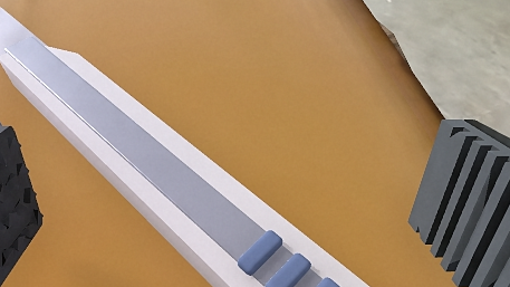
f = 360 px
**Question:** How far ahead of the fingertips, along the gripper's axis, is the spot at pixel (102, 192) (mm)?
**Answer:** 14

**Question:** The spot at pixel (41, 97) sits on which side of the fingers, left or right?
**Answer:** left

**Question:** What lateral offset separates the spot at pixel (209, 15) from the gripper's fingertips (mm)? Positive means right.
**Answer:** -6

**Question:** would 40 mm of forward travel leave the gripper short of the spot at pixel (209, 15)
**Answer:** Yes.

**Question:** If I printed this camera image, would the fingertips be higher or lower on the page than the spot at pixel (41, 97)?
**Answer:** Lower.

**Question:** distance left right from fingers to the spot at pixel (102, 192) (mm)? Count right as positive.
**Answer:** -33

